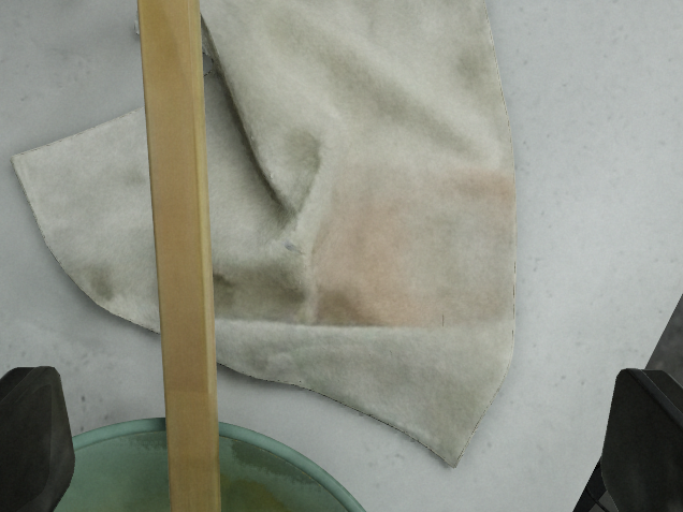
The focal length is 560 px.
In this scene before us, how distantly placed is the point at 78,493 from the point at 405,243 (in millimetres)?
179

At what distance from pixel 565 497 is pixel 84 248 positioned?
0.860 ft

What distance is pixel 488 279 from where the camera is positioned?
28.4 centimetres

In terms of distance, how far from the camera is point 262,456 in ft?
0.644

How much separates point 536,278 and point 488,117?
0.092 meters

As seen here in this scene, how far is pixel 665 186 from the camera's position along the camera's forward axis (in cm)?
30.8

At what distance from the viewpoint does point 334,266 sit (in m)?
0.268

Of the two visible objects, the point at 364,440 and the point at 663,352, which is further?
the point at 663,352

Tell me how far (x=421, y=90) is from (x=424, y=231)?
0.254 feet

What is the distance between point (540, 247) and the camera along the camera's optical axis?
0.971 feet

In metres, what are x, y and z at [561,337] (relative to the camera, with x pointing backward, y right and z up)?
(-0.284, 0.111, -0.041)

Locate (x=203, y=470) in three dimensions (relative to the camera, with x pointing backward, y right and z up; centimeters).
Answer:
(-17.6, -4.3, -6.8)

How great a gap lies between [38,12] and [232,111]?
13.2 cm

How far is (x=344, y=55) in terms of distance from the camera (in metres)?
0.294

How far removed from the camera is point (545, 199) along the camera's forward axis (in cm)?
30.3

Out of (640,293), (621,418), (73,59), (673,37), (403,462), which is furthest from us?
(673,37)

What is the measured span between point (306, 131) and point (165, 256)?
14.7cm

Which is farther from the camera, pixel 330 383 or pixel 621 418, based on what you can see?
pixel 330 383

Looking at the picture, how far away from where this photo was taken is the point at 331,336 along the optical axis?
0.835 feet

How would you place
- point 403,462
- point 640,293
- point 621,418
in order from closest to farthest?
point 621,418
point 403,462
point 640,293

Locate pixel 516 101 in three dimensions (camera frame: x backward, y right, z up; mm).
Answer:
(-318, 99, 88)

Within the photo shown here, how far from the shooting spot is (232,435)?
0.591ft
